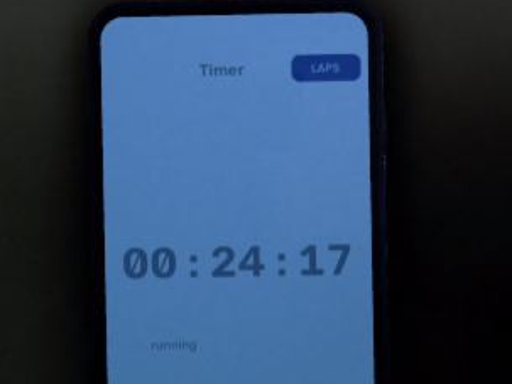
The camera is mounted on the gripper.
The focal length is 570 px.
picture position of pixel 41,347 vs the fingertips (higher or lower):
lower
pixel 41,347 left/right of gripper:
left
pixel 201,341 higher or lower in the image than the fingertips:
lower
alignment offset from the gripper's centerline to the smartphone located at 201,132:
left: 8 mm, up: 28 mm
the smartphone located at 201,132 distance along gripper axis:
27 mm
